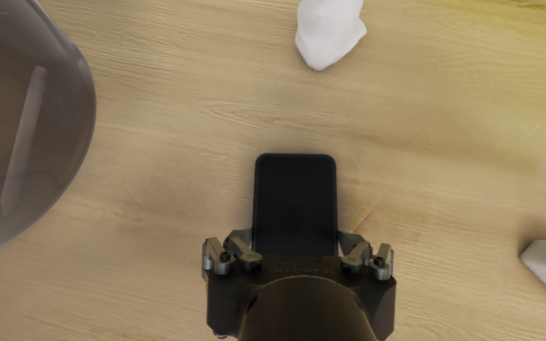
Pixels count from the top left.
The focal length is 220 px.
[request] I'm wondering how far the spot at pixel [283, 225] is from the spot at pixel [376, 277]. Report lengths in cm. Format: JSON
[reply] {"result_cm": 11.4}
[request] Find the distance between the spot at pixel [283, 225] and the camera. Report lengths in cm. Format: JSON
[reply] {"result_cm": 21.1}
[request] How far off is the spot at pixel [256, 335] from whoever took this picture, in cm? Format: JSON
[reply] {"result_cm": 6.2}
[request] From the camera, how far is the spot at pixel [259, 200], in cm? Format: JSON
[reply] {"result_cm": 21.7}
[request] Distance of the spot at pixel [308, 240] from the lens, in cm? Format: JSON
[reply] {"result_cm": 20.7}
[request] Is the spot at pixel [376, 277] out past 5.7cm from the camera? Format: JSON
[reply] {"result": true}
